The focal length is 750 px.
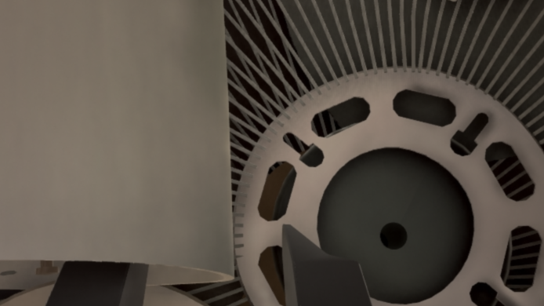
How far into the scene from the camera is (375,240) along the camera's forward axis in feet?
0.728

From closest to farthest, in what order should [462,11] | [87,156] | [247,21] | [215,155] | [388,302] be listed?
[87,156]
[215,155]
[388,302]
[462,11]
[247,21]

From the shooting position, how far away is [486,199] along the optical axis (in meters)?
0.216

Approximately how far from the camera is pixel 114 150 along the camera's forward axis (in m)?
0.133

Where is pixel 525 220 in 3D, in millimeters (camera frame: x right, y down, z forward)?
(71, 19, 215)

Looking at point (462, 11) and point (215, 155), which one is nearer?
point (215, 155)

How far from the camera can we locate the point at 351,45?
0.250 meters

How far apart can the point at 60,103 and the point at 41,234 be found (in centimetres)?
2.3

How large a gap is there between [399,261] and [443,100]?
0.181 ft

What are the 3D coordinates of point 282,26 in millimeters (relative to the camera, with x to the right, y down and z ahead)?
(4, -46, 274)

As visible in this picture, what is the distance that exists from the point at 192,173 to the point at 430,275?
0.101m

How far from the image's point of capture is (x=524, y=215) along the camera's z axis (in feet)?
0.705

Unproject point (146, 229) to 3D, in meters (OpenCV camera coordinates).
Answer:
(-0.023, 0.014, 0.135)

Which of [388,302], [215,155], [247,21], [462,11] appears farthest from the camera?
[247,21]

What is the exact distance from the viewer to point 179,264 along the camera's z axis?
14.0 cm

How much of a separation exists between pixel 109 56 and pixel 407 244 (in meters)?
0.119

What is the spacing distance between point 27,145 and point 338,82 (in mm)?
114

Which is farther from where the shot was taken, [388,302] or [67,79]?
[388,302]

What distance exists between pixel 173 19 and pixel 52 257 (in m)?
0.053

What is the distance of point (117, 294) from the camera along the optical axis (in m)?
0.128

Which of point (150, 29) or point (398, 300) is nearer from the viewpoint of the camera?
point (150, 29)

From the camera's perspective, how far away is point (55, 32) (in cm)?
13.1

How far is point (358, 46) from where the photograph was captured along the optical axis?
0.222 meters
